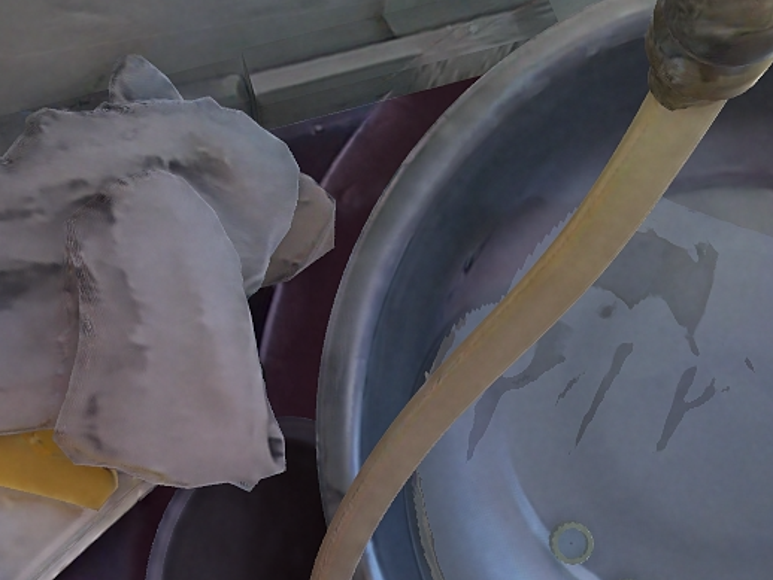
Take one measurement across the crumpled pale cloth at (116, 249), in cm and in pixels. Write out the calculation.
Physical size ≈ 17.6 cm
Endpoints: (66, 456), (161, 71)
Size in the image = √((161 - 66)² + (456 - 71)²) = 397 px
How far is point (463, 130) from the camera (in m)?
0.340
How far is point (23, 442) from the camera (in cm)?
37.8
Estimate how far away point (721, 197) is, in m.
0.420
